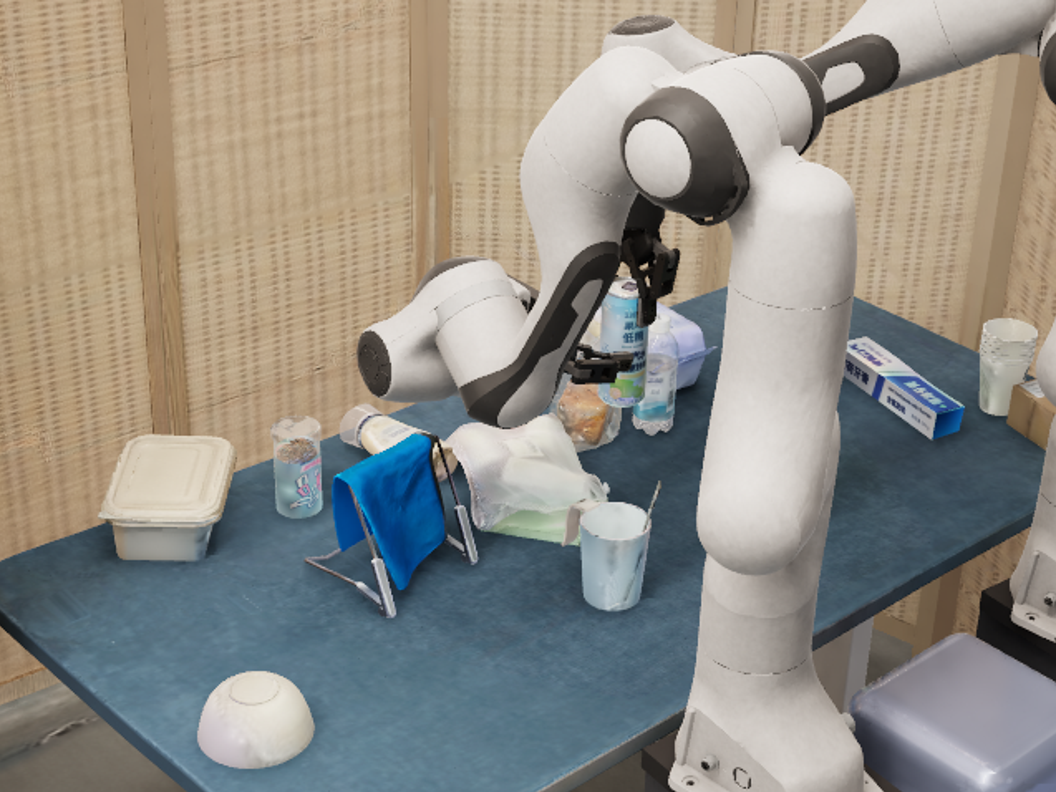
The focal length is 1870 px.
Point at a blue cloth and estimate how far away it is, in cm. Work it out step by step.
Pixel: (408, 529)
Edges: (381, 452), (398, 589)
Size in the image = sqrt((398 - 381)^2 + (589 - 452)^2) = 138 px
Physical size: about 15.8 cm
Depth = focal length * physical size / size in the image = 1870 * 15.8 / 138 = 214.1 cm
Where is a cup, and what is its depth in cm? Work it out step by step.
Pixel: (614, 565)
Edges: (595, 607), (610, 502)
Size in the image = sqrt((610 - 595)^2 + (607 - 502)^2) = 106 px
Physical size: about 12.1 cm
Depth = focal length * physical size / size in the image = 1870 * 12.1 / 106 = 213.5 cm
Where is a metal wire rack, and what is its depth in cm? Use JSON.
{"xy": [383, 589], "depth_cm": 209.4}
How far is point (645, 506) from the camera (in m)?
2.337
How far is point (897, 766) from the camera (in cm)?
193.9
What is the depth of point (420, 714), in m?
1.956
